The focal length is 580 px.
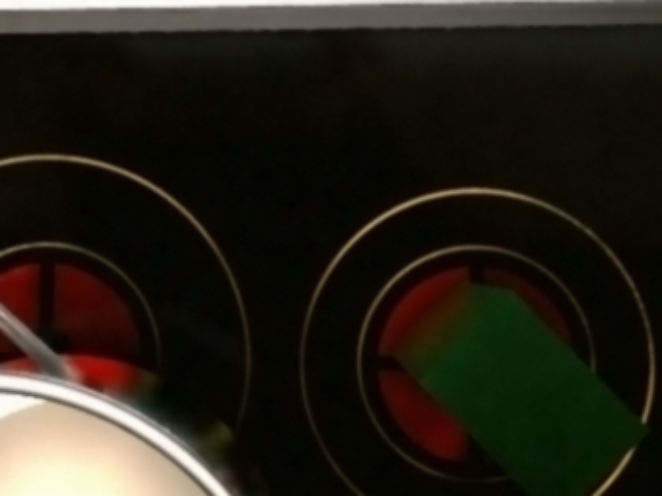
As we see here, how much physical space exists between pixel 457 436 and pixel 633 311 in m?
0.056

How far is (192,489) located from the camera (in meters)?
0.149

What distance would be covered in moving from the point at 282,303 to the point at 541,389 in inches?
2.53

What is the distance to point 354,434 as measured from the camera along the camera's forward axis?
6.07 inches

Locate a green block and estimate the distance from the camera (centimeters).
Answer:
[549, 444], 12.1 centimeters

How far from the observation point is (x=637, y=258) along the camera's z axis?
0.161 meters

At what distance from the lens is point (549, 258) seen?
159 millimetres

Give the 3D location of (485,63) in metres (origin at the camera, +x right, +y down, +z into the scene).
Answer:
(0.038, -0.049, 0.157)

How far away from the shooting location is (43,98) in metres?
0.146

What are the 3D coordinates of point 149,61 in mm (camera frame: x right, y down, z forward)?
(-50, -50, 149)

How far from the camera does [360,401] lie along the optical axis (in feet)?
0.506

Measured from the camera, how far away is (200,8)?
0.495ft

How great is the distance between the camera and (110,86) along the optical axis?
148 mm
